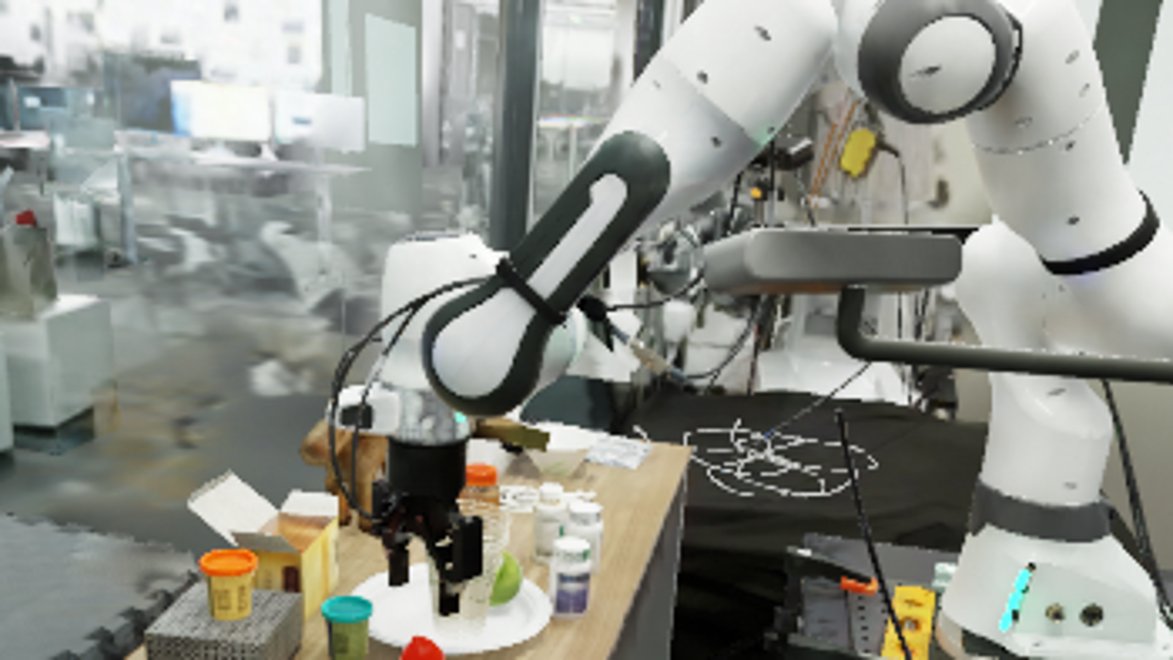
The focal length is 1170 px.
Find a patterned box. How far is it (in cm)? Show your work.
Location: (199, 638)
Edge pixels: (144, 630), (297, 643)
Apparent size = sqrt((297 - 144)^2 + (643 - 630)^2) = 154 px
Physical size: about 14.3 cm
Distance from the camera = focal length * physical size / apparent size = 1170 * 14.3 / 154 = 108.6 cm
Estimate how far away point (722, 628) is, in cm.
208.6
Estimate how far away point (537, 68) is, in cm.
261.1
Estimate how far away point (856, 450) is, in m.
2.72
